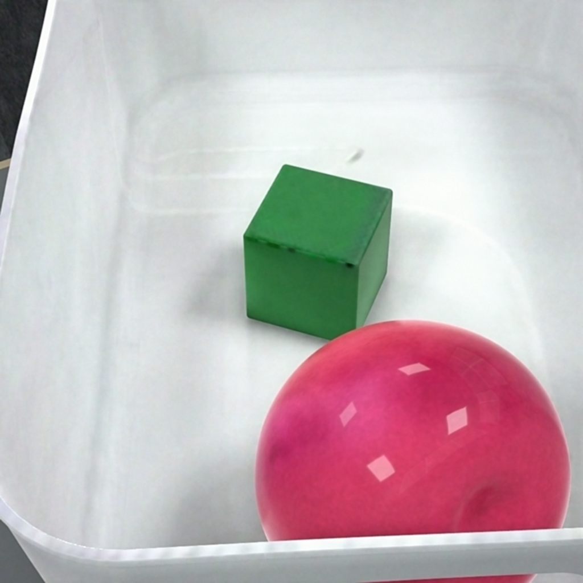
the spot at (x=44, y=233) depth from viewpoint: 32.4 centimeters
the green cube at (x=308, y=274) depth from viewpoint: 36.5 centimeters
depth of the spot at (x=16, y=223): 30.1 centimeters
